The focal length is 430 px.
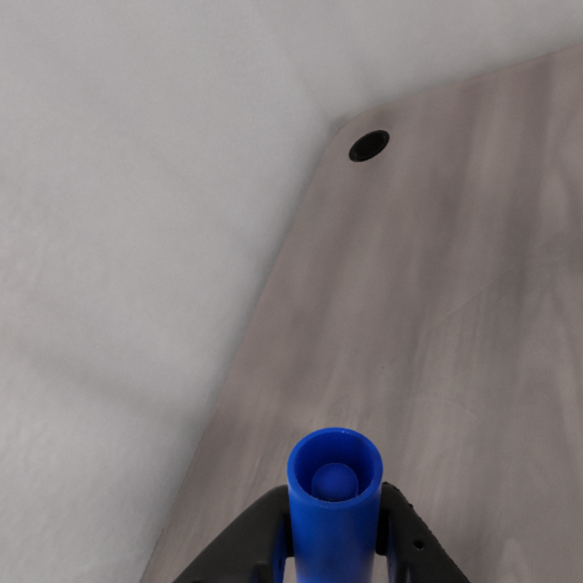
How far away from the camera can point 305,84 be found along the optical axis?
650 millimetres

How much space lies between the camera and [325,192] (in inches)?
22.88

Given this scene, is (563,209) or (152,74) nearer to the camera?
(563,209)

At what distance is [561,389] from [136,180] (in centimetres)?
40.5

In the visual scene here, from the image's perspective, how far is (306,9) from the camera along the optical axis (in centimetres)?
57.3

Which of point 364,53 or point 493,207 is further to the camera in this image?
point 364,53

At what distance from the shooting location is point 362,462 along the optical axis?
63 mm

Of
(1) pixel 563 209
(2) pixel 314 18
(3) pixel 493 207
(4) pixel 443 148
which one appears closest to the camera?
(1) pixel 563 209

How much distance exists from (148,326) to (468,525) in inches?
12.91

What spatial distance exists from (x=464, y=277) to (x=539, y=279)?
64 millimetres

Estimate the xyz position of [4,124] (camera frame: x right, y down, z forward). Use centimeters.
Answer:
(-20.7, -12.0, 36.3)

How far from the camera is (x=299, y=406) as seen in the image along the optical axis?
40.0 cm

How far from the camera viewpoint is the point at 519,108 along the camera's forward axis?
1.518ft

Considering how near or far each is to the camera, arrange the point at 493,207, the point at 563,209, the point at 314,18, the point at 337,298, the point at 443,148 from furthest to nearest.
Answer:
the point at 314,18 > the point at 443,148 > the point at 337,298 > the point at 493,207 > the point at 563,209

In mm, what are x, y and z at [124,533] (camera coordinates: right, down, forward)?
(-150, 223, 404)

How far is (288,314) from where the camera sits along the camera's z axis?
19.02 inches

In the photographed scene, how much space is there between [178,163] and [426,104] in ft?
1.062

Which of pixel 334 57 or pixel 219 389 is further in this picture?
pixel 334 57

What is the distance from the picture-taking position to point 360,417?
356mm

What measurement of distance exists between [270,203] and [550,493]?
45.1 cm

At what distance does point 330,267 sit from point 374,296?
3.14 inches

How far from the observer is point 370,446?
0.060 m

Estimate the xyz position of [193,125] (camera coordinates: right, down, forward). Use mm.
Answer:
(-98, -173, 495)
